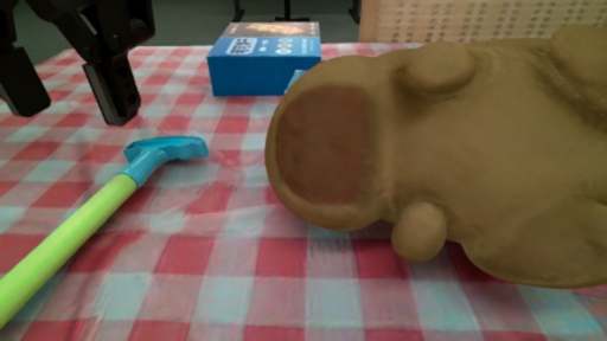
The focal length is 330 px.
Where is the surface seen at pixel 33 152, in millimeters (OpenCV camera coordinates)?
(-253, -17, 307)

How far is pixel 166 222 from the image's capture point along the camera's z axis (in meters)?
0.235

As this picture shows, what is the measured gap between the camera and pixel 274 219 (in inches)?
9.31

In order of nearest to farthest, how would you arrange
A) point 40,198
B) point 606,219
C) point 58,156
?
point 606,219
point 40,198
point 58,156

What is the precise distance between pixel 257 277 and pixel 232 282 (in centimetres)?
1.5

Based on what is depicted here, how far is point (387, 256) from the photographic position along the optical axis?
8.28 inches

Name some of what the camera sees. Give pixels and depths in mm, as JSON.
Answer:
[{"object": "brown capybara plush", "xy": [532, 174], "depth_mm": 137}]

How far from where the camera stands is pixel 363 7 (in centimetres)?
56.4

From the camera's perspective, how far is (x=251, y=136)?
32.8 cm

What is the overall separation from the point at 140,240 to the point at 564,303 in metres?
0.261

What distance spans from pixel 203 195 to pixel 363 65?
15.8cm

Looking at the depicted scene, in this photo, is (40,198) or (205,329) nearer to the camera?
(205,329)

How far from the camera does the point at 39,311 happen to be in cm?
18.0

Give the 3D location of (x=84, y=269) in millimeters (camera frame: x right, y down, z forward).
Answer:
(-135, 61, 201)

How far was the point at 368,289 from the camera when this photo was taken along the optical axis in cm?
19.2

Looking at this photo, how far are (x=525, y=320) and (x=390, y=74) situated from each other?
0.151 meters

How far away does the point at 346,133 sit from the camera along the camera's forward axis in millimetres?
162

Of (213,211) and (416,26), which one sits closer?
(213,211)
